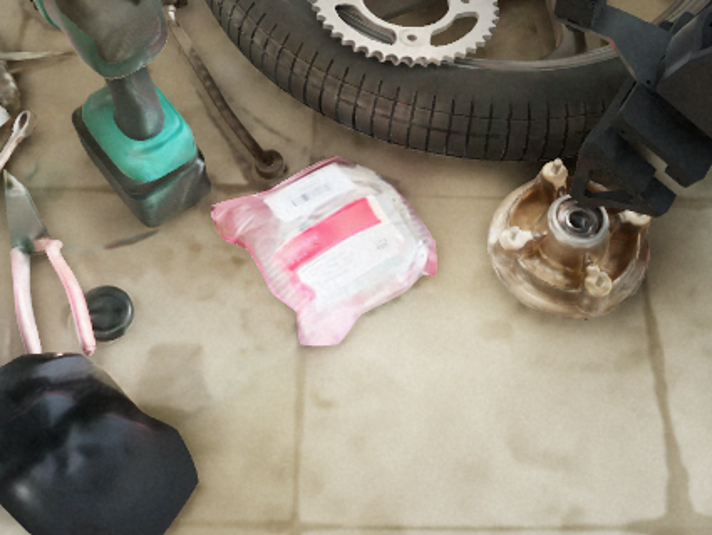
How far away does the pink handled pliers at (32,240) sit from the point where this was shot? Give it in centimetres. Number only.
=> 76.2
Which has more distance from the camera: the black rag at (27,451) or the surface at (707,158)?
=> black rag at (27,451)
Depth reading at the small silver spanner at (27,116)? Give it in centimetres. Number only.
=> 81.4
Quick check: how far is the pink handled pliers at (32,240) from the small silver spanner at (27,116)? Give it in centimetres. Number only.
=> 12.4
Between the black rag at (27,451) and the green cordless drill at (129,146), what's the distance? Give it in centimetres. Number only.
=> 23.9
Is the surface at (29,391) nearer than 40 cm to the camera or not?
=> No.
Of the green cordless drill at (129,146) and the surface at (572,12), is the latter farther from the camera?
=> No.
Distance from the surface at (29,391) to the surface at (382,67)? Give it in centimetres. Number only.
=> 37.6
